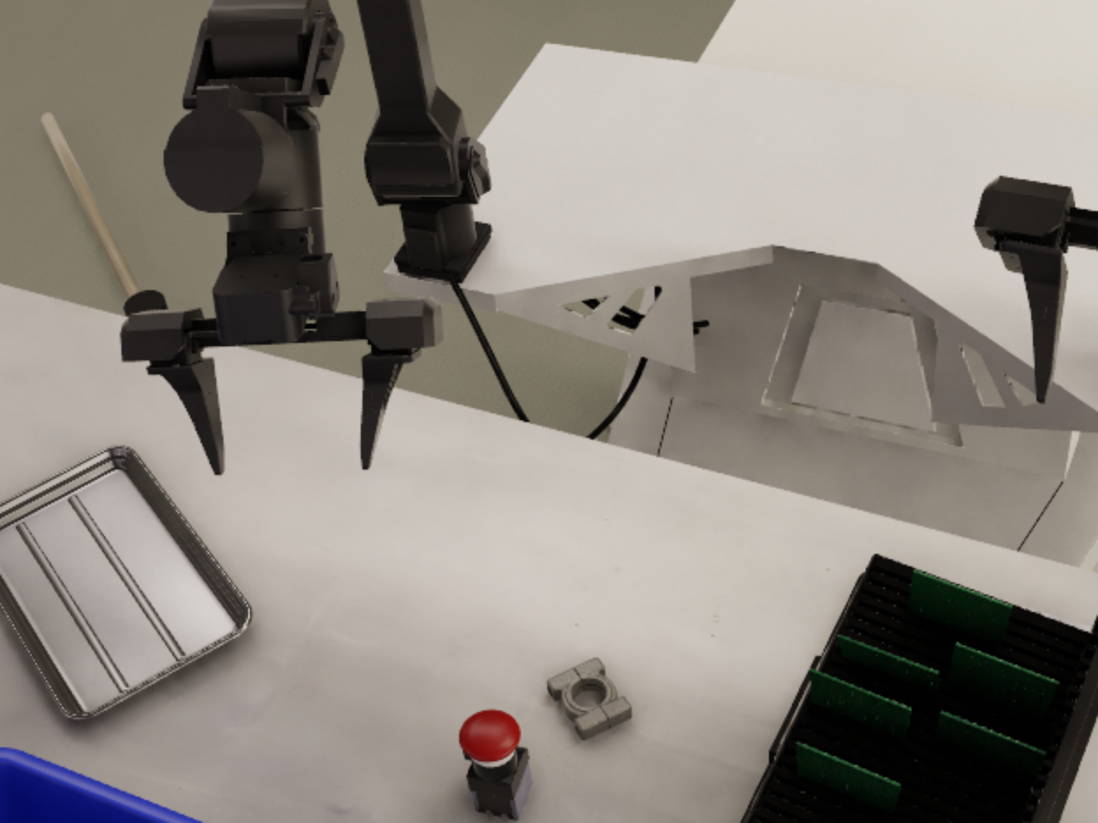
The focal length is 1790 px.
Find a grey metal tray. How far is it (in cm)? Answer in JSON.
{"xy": [87, 630], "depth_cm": 128.8}
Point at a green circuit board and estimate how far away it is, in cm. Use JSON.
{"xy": [889, 721], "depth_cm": 106.0}
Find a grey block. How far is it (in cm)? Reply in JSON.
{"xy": [590, 721], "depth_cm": 114.5}
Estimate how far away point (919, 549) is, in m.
1.215
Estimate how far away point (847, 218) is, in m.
1.452
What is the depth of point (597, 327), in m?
1.496
